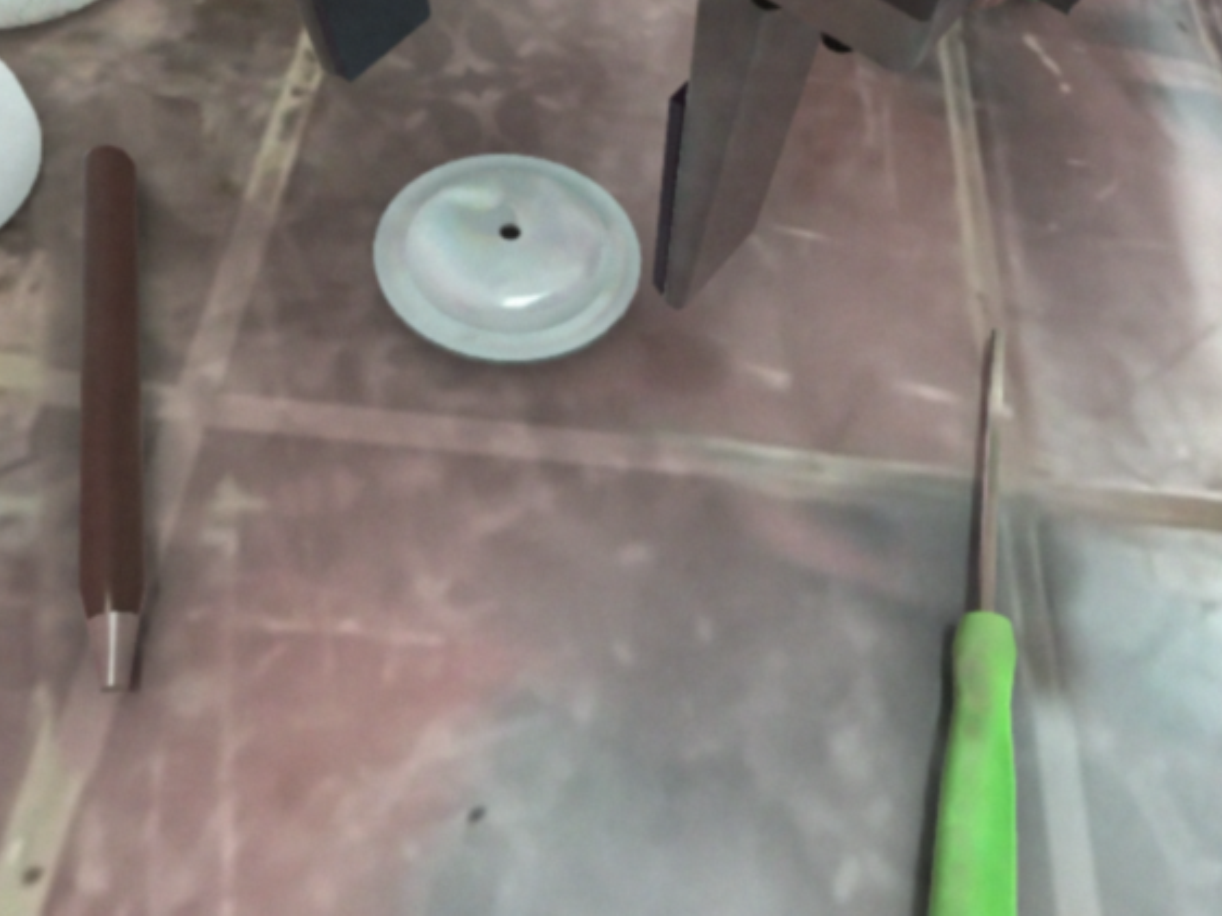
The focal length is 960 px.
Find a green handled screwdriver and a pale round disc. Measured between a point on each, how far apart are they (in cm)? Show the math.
Green handled screwdriver: pixel (982, 732), depth ≈ 14.4 cm
Pale round disc: pixel (565, 244), depth ≈ 18.1 cm
Difference across the image ≈ 10.4 cm
Depth difference = 18.1 − 14.4 = 3.7 cm
Straight-line distance = √(difference across the image² + depth difference²) = √(10.4² + 3.7²) = 11.0 cm
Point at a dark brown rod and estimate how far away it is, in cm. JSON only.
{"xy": [109, 454], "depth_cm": 14.6}
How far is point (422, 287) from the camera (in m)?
0.177
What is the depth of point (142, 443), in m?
0.152
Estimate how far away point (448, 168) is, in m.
0.193
